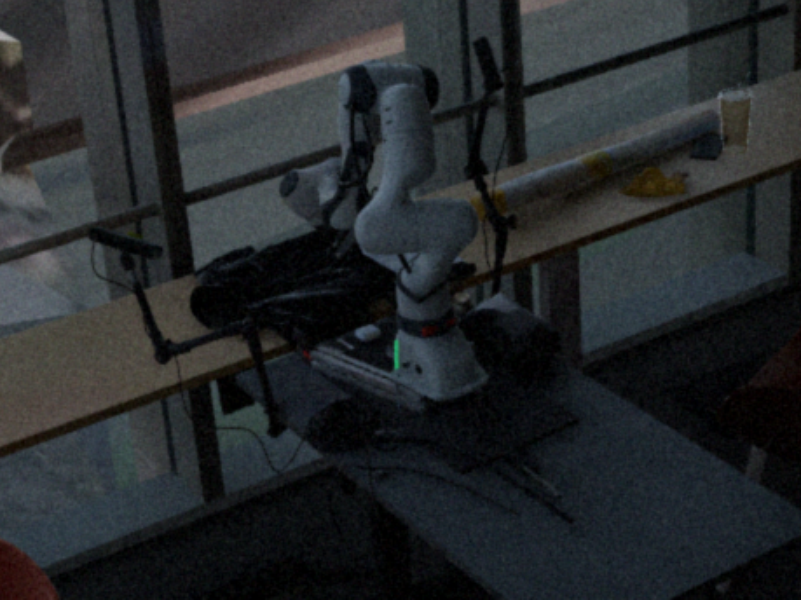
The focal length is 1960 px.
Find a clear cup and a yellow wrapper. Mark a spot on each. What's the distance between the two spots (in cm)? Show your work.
Clear cup: pixel (740, 98), depth ≈ 510.6 cm
Yellow wrapper: pixel (650, 182), depth ≈ 500.8 cm
Gap in the image plane ≈ 33.7 cm
Depth gap = 510.6 - 500.8 = 9.8 cm
Straight-line distance = √(gap in the image plane² + depth gap²) = √(33.7² + 9.8²) = 35.1 cm
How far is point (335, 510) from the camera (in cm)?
518.8
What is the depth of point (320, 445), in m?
4.079
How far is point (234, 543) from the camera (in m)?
5.095
